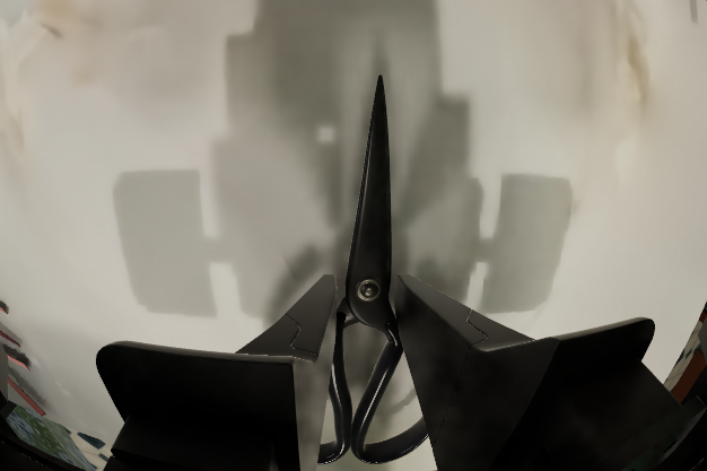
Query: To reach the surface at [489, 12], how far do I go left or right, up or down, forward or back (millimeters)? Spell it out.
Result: Right by fifty millimetres, up by one hundred millimetres, forward by twenty millimetres
